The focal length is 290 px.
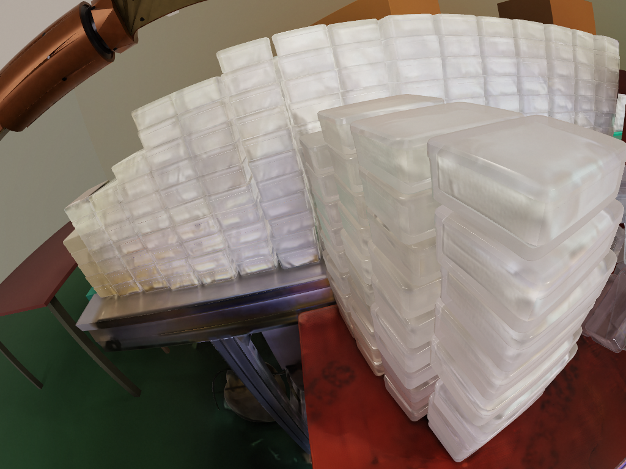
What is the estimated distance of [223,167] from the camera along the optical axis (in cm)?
31.9

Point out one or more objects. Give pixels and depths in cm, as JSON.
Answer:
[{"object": "translucent box", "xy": [499, 173], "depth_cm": 7.0}]

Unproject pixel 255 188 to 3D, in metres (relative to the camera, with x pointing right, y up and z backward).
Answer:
(-0.074, 0.060, -0.367)

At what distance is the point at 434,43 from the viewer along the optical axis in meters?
0.25

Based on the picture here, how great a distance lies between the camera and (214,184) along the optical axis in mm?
329

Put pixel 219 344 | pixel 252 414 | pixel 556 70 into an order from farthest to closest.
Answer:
1. pixel 252 414
2. pixel 219 344
3. pixel 556 70

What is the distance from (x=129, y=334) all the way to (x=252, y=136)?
0.40 metres

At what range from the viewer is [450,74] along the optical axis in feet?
0.90

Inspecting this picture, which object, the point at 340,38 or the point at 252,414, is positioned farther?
the point at 252,414

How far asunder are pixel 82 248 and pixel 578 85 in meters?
0.84

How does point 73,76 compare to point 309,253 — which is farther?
point 309,253

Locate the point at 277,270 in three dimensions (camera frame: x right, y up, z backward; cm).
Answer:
(-5.1, -5.2, -40.6)

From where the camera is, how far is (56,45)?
12.1cm

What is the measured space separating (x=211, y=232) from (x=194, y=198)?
0.05m

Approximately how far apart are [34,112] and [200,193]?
0.711 ft

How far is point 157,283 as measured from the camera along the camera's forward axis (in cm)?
41.3

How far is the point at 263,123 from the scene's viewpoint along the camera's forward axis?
29.6cm

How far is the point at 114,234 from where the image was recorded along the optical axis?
1.179ft
